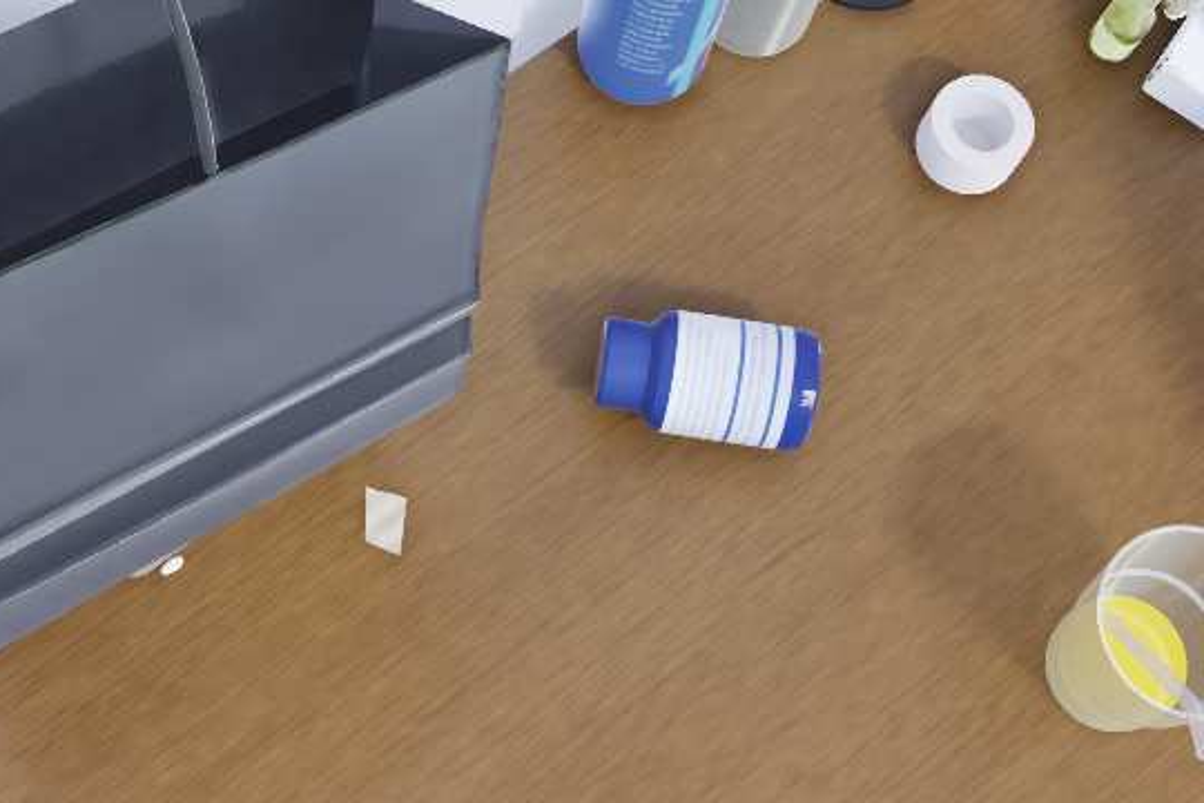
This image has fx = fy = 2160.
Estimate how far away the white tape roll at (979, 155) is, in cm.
106.2
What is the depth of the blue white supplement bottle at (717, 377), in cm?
99.0
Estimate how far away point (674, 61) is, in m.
1.038
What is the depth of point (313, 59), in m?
0.746
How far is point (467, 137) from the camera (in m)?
0.644
